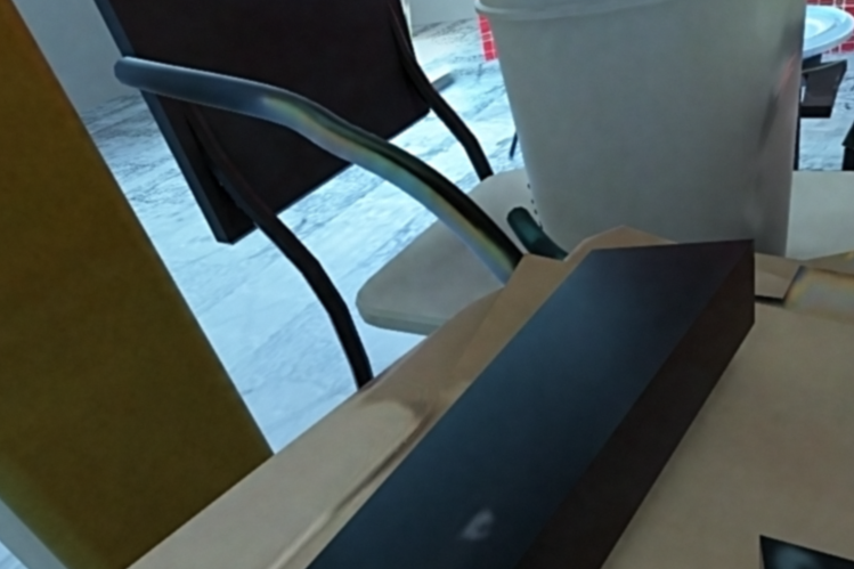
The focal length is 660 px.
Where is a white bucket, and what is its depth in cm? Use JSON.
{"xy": [691, 83], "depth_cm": 39.6}
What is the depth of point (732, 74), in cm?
39.9
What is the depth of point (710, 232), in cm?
45.9
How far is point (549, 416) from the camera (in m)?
0.161
